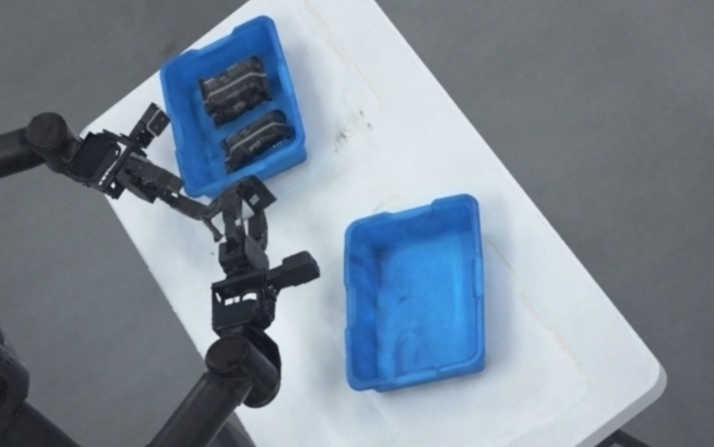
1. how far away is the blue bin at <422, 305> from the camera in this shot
~3.71 meters
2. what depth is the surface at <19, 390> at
~3.28 meters
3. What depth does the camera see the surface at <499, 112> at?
~4.80 meters
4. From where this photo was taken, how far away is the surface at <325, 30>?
~4.09 meters
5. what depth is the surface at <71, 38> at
~5.45 meters
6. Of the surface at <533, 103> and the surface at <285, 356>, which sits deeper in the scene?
The surface at <533, 103>
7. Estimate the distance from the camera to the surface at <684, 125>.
~4.58 meters
